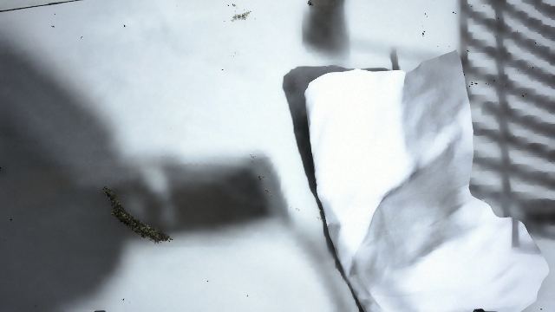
- Is the surface at (167, 42) less than 40 centimeters away from where the picture was taken?
Options: No | Yes
- Yes
- Camera-to-white cloth @ (370, 149) range?
Options: 9 centimeters | 18 centimeters | 4 centimeters
- 18 centimeters
- Depth estimate for the surface at (532, 15), please.
Options: 84 centimeters | 21 centimeters | 42 centimeters | 170 centimeters
- 21 centimeters
